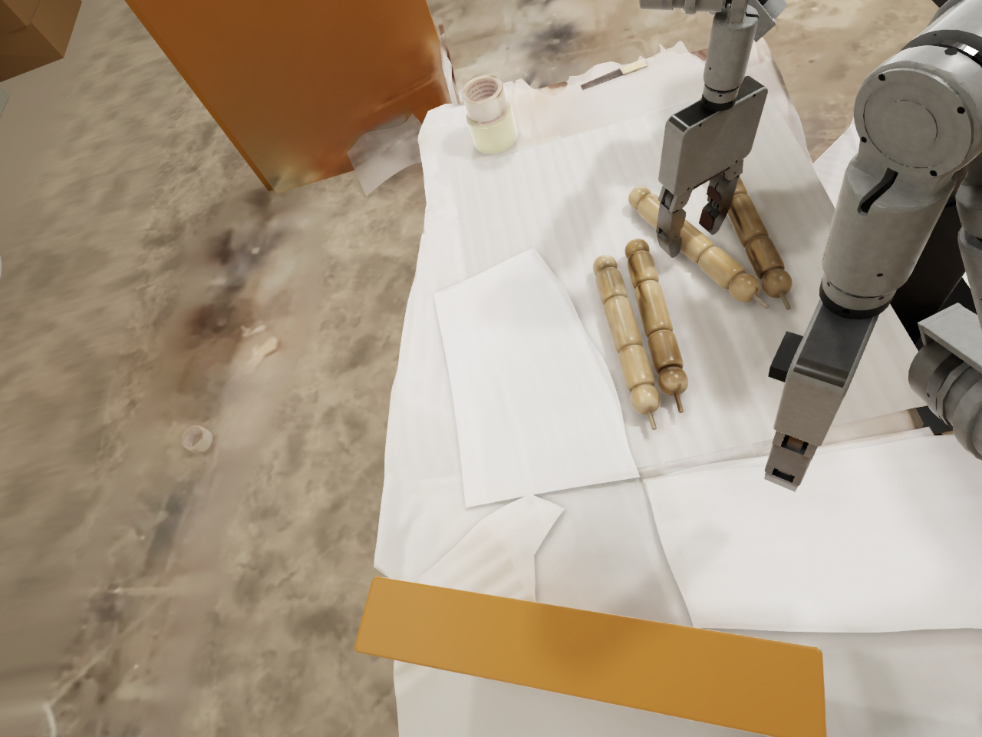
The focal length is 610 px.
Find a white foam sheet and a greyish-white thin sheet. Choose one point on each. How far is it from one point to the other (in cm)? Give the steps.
White foam sheet: at (527, 410), depth ≈ 104.4 cm
Greyish-white thin sheet: at (397, 147), depth ≈ 238.0 cm
Difference across the image ≈ 103.5 cm
Depth difference = 238.0 − 104.4 = 133.6 cm
Distance = √(difference across the image² + depth difference²) = √(103.5² + 133.6²) = 169.0 cm
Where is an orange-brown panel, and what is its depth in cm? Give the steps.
Location: (589, 651)
Edges: (360, 622), (824, 696)
Apparent size = √((824 − 360)² + (696 − 622)²) = 470 px
True size ≈ 38.6 cm
Distance = focal length × true size / apparent size = 610 × 38.6 / 470 = 50.1 cm
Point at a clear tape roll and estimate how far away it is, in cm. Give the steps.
Location: (479, 97)
Edges: (478, 76), (491, 120)
Apparent size = √((491 − 478)² + (120 − 76)²) = 46 px
True size ≈ 10.3 cm
Distance = focal length × true size / apparent size = 610 × 10.3 / 46 = 136.6 cm
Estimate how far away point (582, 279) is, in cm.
115.8
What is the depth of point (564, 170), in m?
1.308
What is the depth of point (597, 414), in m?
1.007
